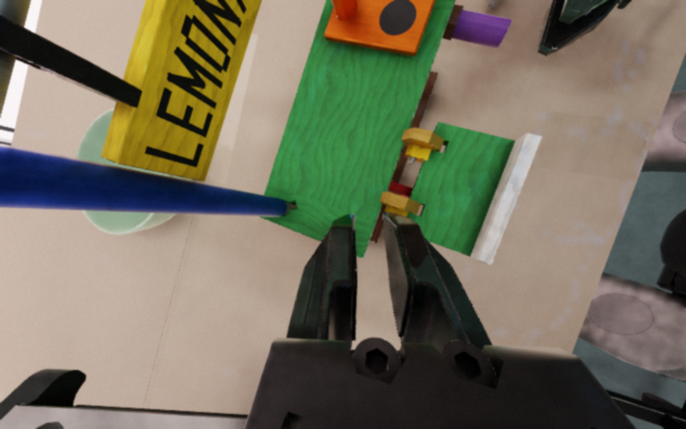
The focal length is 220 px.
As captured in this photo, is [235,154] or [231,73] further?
[235,154]

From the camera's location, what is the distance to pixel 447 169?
0.437ft

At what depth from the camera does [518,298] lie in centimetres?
19.2

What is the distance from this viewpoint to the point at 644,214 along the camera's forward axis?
77.2 cm

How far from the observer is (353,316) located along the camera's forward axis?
61 mm

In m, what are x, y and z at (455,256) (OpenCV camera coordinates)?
(0.103, 0.038, 0.204)

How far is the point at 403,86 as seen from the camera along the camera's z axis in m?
0.139

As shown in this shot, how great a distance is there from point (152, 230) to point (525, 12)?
1.513 ft

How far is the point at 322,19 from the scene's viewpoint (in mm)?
153

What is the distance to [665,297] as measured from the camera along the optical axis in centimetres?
24.6

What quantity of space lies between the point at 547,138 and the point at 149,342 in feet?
1.609

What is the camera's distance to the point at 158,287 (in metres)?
0.287

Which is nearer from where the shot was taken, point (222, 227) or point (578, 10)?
point (578, 10)

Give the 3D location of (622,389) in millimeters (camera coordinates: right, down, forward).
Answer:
(971, 608, 779)

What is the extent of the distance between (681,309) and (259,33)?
545mm

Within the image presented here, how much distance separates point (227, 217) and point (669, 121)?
0.539m

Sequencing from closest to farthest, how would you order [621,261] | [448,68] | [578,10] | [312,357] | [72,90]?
[312,357] → [578,10] → [448,68] → [72,90] → [621,261]

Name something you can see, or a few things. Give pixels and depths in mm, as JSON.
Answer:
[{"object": "purple brown bar", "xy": [467, 26], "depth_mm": 140}, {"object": "pole", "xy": [34, 171], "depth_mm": 45}, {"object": "sign", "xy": [204, 35], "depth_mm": 69}]
